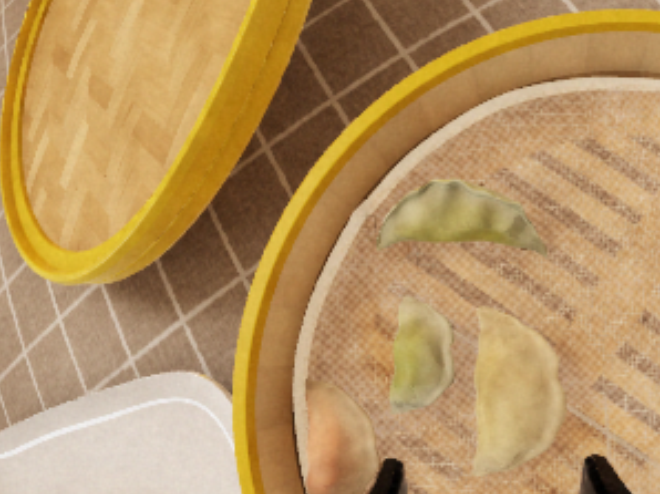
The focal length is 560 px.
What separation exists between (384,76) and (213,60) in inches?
3.45

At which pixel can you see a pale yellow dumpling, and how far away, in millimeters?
(503, 417), 154 millimeters

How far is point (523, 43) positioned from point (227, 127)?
103 mm

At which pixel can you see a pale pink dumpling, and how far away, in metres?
(339, 424), 0.180 metres

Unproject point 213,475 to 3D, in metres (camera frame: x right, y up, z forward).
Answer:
(-0.057, -0.101, 0.236)

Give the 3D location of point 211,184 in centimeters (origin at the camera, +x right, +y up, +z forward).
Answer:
(-4.4, 2.3, 20.2)

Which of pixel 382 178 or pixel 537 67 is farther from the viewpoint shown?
pixel 382 178

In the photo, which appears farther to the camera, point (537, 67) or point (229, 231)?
point (229, 231)

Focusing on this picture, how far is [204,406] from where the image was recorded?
0.237 meters

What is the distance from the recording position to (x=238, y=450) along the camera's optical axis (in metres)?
0.170

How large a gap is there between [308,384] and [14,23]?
401 mm

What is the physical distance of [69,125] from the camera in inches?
11.10

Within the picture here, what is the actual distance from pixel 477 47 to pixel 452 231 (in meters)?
0.061

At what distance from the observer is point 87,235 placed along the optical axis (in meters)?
0.251

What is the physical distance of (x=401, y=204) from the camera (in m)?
0.179

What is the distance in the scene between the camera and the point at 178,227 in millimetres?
211

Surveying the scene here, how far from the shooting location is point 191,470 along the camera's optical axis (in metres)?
0.242

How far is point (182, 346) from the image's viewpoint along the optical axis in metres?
0.266

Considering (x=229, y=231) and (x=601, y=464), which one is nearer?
(x=601, y=464)
